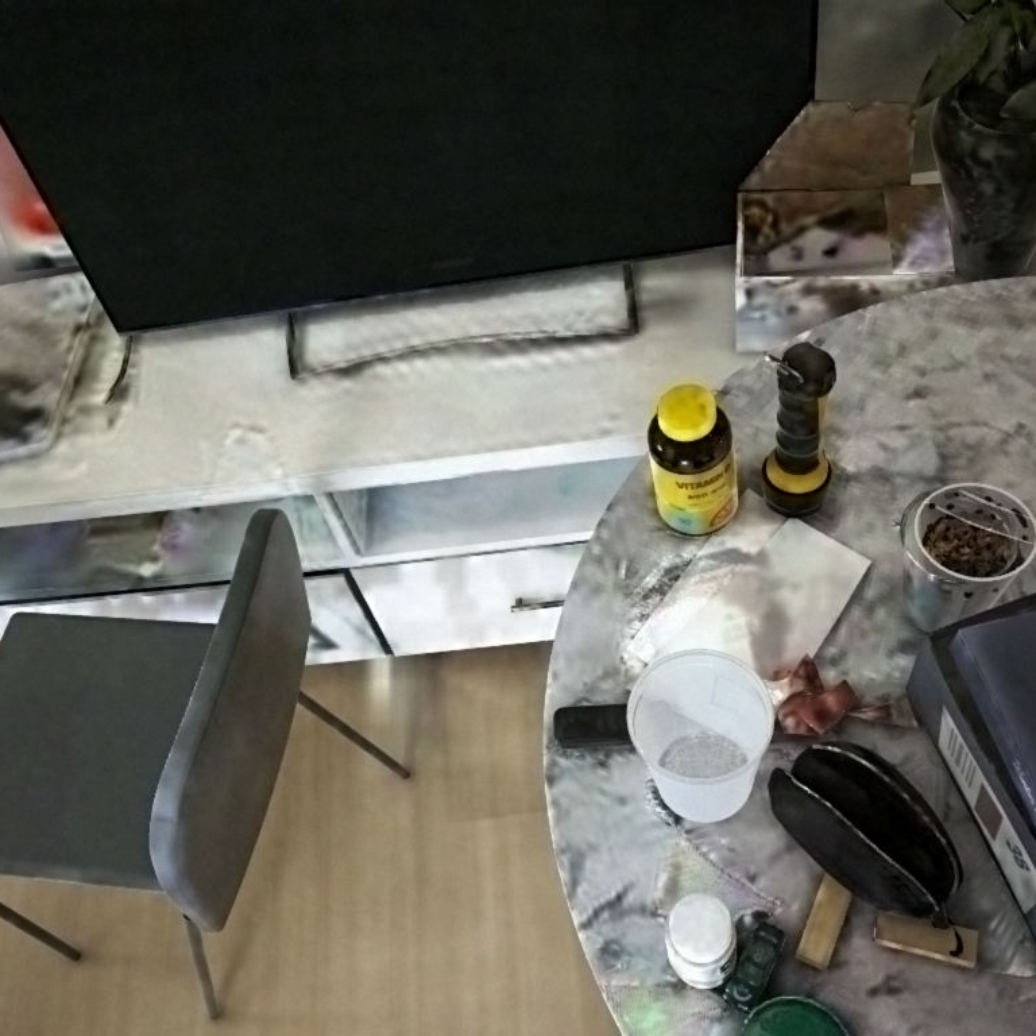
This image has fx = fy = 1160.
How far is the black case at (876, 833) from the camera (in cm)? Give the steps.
True span ≈ 9.7 cm
Endpoints: (833, 878), (918, 792)
Span in pixels = sqrt((918 - 833)^2 + (878 - 792)^2) = 121 px
Depth = focal length * true span / span in pixels = 1160 * 9.7 / 121 = 93.0 cm
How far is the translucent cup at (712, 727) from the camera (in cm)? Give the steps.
True span ≈ 11.3 cm
Endpoints: (647, 763), (769, 697)
Span in pixels = sqrt((769 - 647)^2 + (763 - 697)^2) = 139 px
Depth = focal length * true span / span in pixels = 1160 * 11.3 / 139 = 94.3 cm
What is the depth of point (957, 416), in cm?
120.7
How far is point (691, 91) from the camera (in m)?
1.344
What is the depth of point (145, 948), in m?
1.784
